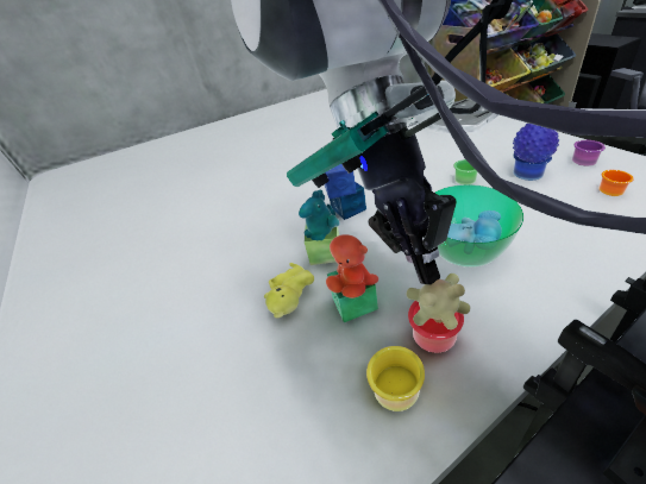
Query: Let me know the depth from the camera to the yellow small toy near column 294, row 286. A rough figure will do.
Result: Close to 51 cm.
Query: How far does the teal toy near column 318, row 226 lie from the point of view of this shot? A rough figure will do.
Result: It's 54 cm away.
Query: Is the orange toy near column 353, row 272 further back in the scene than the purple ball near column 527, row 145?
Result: No.
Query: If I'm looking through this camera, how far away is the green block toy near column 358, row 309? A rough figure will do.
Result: Looks like 48 cm.
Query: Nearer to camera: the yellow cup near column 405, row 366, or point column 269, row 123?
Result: Closer: the yellow cup near column 405, row 366
